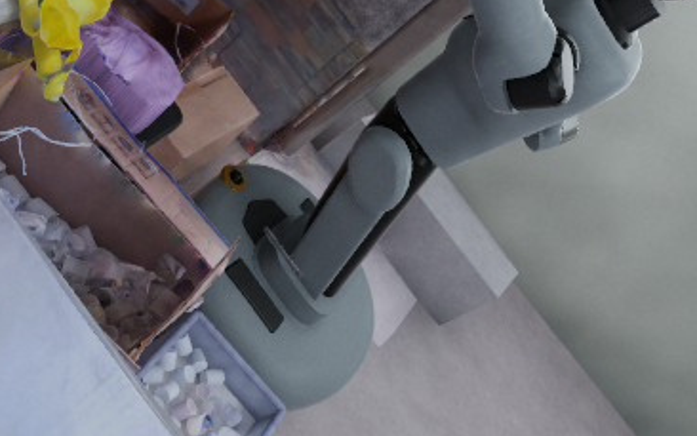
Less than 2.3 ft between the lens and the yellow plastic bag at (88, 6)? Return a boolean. False
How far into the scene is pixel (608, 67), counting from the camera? 3.7 ft
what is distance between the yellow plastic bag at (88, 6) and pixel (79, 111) 0.5 ft
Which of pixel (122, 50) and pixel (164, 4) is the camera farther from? Pixel (164, 4)
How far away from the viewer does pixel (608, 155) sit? 8.6 ft
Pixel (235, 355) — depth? 4.7 ft
